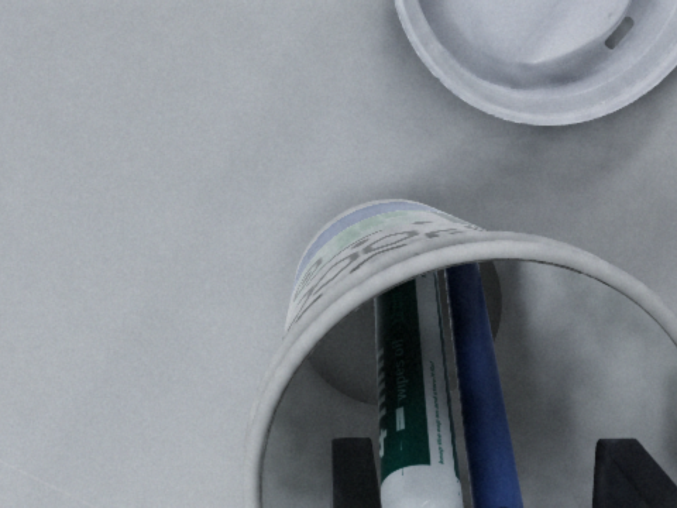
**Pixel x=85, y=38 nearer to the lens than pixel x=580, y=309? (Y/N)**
N

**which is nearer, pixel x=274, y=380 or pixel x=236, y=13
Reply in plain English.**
Of pixel x=274, y=380 and pixel x=236, y=13, nearest the camera position is pixel x=274, y=380.

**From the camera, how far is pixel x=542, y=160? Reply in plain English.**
In this image, the depth of pixel x=542, y=160 is roughly 282 mm.

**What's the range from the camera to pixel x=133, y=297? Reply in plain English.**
Pixel x=133, y=297 lies at roughly 280 mm from the camera.

